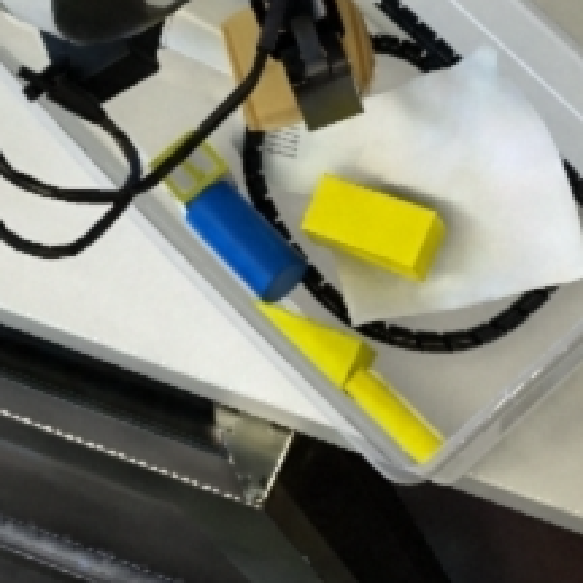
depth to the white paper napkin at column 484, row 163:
1194 mm
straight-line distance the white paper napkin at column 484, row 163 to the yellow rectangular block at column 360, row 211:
66 mm
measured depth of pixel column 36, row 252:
920 mm
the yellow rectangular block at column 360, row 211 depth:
1183 mm
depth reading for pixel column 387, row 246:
1174 mm
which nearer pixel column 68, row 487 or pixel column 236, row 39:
pixel column 236, row 39
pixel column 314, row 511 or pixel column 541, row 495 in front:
pixel column 541, row 495
